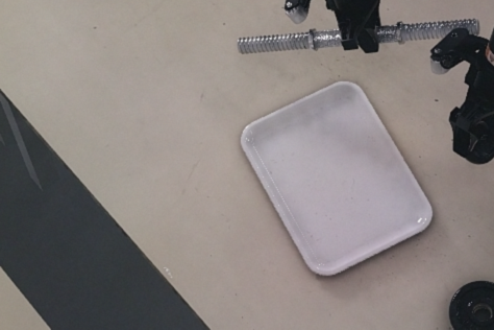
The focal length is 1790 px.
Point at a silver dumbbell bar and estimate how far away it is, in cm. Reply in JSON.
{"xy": [277, 42], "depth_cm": 258.9}
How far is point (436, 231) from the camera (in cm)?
255.0
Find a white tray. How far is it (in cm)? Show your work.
Pixel: (377, 201)
Edges: (276, 210), (394, 144)
Size in the image = √((394 − 276)² + (210 − 144)²) = 135 px
Real size ≈ 19.8 cm
Depth = focal length × real size / size in the image = 1790 × 19.8 / 135 = 262.5 cm
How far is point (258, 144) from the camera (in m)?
2.602
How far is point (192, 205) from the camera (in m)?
2.568
